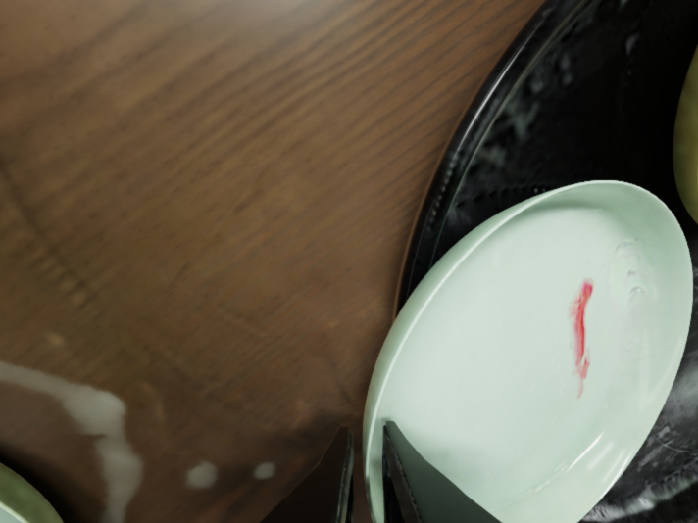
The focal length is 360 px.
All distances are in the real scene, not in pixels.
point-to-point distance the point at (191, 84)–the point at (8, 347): 11.4 cm
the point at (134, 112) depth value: 11.6 cm
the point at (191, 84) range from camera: 11.7 cm
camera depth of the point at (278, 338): 15.1 cm
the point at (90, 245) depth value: 12.4 cm
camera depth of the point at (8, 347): 12.7 cm
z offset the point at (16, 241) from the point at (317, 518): 4.9 cm
